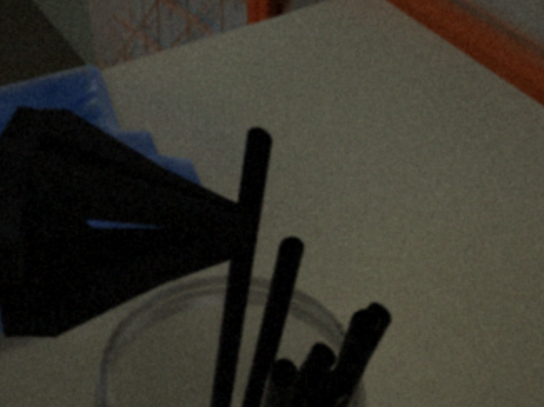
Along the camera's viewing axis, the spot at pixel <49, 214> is 29 cm out.
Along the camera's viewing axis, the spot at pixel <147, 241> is 34 cm out.
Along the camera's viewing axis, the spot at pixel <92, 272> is 33 cm out.
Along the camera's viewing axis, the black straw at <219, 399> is 38 cm out.
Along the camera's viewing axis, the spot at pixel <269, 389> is 29 cm out.
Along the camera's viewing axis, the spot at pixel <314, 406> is 31 cm out.
